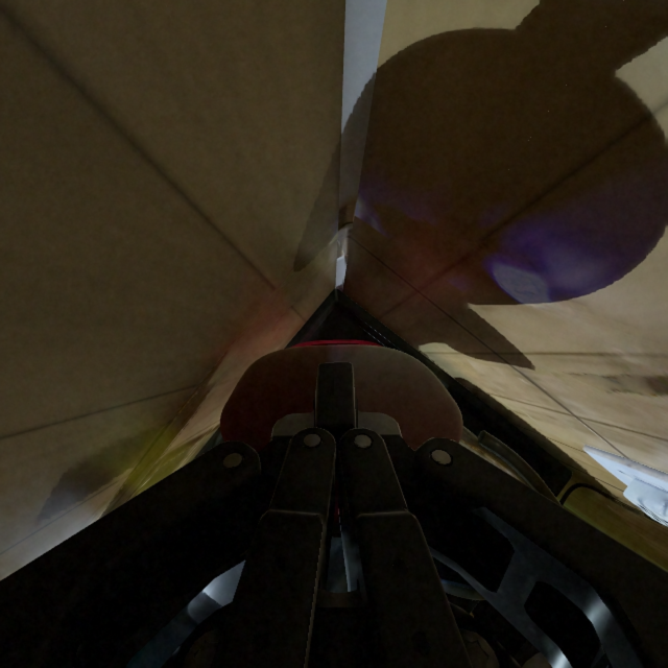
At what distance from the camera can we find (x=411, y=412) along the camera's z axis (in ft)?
0.527

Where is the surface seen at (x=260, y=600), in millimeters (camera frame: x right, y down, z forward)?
(-10, 38, 44)

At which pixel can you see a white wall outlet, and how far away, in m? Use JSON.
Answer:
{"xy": [640, 483], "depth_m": 0.281}

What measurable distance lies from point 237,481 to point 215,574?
0.084 feet

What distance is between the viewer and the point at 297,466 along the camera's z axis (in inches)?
2.73

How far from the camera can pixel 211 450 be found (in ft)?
0.241

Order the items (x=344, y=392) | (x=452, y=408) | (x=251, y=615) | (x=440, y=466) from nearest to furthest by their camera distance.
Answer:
(x=251, y=615) < (x=440, y=466) < (x=344, y=392) < (x=452, y=408)

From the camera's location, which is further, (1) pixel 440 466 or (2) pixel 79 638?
(1) pixel 440 466

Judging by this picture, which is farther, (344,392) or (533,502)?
(344,392)

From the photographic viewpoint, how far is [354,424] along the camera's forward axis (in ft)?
0.281

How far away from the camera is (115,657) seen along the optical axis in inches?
2.19

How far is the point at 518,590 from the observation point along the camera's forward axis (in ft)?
0.198

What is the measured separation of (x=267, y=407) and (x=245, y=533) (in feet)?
0.311

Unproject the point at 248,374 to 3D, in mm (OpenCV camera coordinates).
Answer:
(-60, 28, 217)

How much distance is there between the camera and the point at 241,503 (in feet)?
0.226

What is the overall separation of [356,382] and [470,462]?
4.84 inches

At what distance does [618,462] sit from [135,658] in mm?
788

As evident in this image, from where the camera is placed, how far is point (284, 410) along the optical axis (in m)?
0.162
